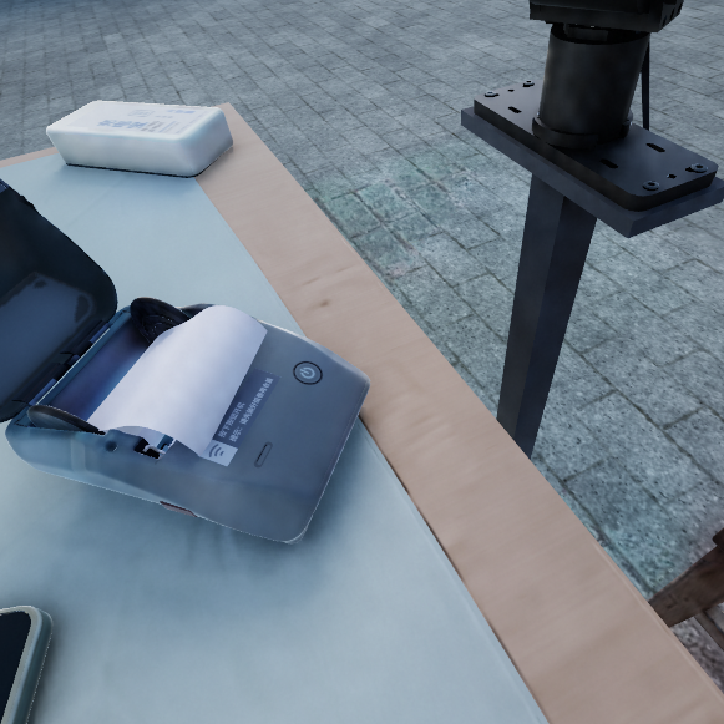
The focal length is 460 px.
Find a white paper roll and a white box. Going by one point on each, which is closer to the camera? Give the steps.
White paper roll: at (193, 360), depth ≈ 16.6 cm
White box: at (168, 127), depth ≈ 37.2 cm
Depths: 16.6 < 37.2
Closer to the camera: white paper roll
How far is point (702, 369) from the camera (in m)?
0.875
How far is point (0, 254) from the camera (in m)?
0.189
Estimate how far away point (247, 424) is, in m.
0.168
